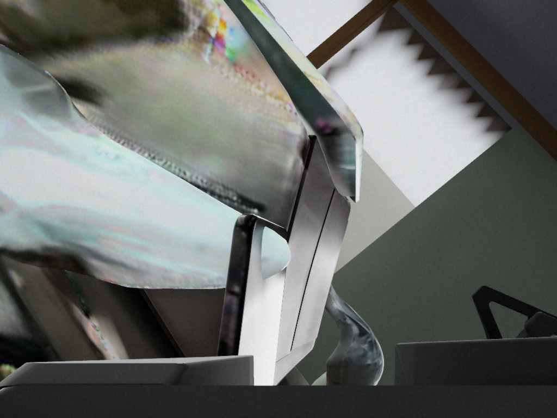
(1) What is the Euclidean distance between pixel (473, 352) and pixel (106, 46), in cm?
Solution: 26.0 cm
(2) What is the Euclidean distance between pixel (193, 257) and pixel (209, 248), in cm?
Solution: 1.0 cm
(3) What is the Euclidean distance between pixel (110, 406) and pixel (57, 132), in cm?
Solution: 21.7 cm
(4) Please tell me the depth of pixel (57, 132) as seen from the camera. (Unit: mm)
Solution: 227 mm
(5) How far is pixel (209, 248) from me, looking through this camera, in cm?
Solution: 21.1 cm
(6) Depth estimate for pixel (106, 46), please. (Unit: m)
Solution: 0.266 m
